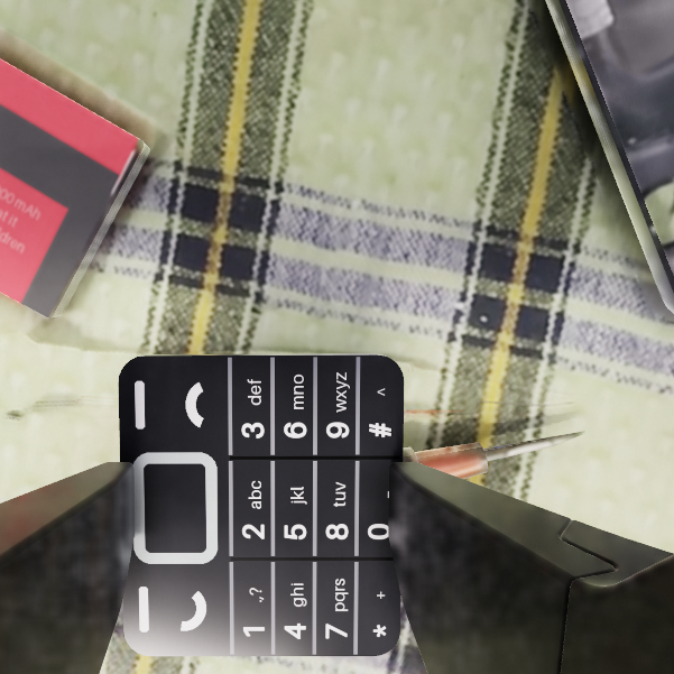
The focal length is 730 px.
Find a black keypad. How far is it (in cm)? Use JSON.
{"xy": [230, 483], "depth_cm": 10.8}
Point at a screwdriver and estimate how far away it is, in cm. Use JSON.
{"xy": [462, 456], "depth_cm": 15.8}
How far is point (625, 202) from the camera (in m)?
0.156
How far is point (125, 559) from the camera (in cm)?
10.0
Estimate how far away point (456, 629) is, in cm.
8.0
